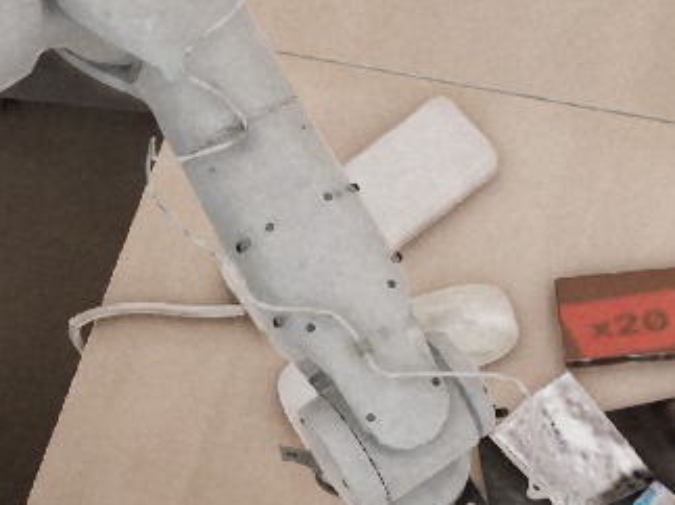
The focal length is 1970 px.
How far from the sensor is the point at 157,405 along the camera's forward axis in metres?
1.567

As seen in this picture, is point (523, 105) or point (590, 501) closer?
point (590, 501)

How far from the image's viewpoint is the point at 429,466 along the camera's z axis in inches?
45.23

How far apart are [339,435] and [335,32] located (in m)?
0.648

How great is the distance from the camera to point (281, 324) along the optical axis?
1.132 m

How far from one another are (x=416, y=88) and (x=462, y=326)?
0.247 metres

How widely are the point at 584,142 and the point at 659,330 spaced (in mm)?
188

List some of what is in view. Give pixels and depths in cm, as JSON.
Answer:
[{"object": "thin cable", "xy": [74, 332], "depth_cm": 160.6}]

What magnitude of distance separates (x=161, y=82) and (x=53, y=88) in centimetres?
132.8

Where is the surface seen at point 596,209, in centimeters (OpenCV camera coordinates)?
(21.2, -3.5, 160.4)

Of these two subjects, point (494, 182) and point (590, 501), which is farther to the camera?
point (494, 182)

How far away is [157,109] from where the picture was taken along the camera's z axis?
1169 millimetres

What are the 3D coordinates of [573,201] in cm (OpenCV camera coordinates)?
(19.3, -4.2, 161.0)

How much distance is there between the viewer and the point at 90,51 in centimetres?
118.2

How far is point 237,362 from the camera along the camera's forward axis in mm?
1577

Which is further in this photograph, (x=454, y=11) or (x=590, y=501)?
(x=454, y=11)

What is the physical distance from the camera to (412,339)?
3.697ft

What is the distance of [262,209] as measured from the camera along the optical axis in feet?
3.718
